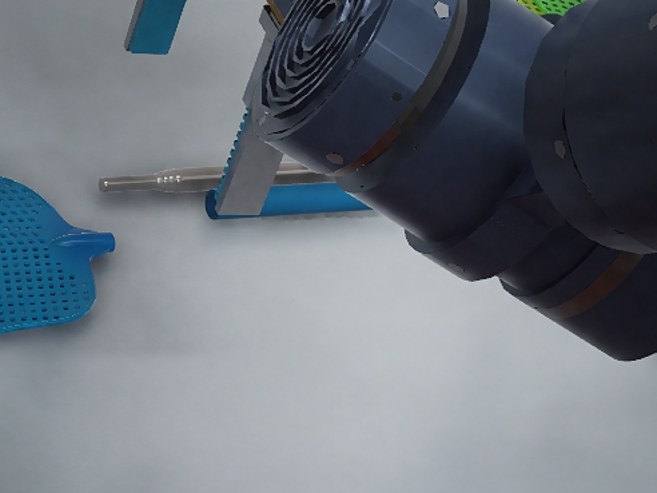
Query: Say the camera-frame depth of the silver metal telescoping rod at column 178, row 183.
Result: 1.45m
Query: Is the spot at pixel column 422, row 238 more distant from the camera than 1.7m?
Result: Nope
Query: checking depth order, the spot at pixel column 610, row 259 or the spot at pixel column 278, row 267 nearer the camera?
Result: The spot at pixel column 610, row 259
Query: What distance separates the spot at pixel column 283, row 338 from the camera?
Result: 1.40m
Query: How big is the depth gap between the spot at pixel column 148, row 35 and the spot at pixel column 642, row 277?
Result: 0.33m
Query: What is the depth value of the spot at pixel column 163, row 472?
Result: 1.32m
